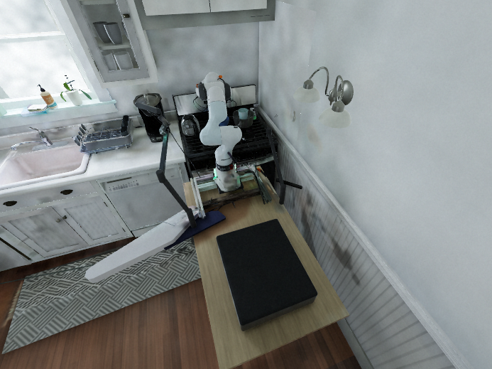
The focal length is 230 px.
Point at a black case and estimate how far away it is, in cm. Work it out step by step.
Location: (255, 249)
Endpoints: (254, 225), (280, 316)
Size in the image = √((280 − 254)² + (316 − 225)²) = 95 px
Actual size ≈ 45.1 cm
Distance = focal length × actual size ÷ size in the image = 230 × 45.1 ÷ 95 = 109.2 cm
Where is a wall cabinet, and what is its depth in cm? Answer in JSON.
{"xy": [95, 5], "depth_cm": 128.6}
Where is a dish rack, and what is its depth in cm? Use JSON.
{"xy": [94, 143], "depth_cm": 172.8}
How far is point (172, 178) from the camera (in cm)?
188.7
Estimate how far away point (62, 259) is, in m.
2.140
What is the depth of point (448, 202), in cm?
77.0
